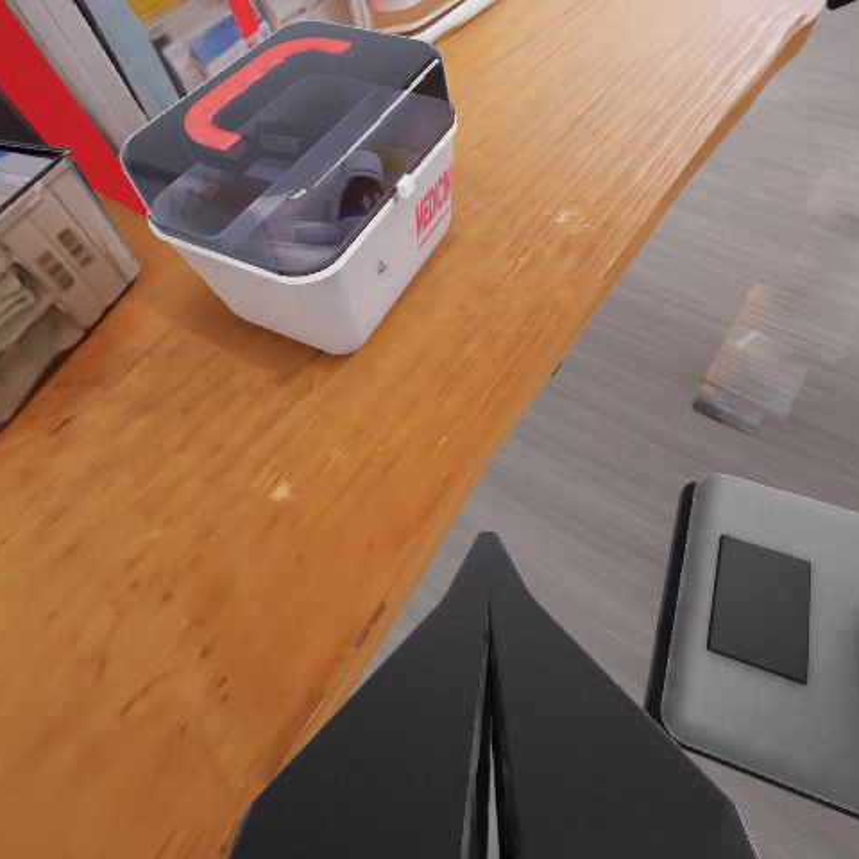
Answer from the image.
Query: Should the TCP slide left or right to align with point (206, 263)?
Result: left
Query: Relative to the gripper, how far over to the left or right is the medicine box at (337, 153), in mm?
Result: left 90 mm
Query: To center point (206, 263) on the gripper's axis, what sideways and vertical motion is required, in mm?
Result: left 202 mm; up 25 mm
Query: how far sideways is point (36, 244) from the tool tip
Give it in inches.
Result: left 13.4 in
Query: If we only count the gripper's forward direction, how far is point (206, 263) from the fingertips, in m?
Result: 0.269 m
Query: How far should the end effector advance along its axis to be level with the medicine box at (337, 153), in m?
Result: 0.242 m
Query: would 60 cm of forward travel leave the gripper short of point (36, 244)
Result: no
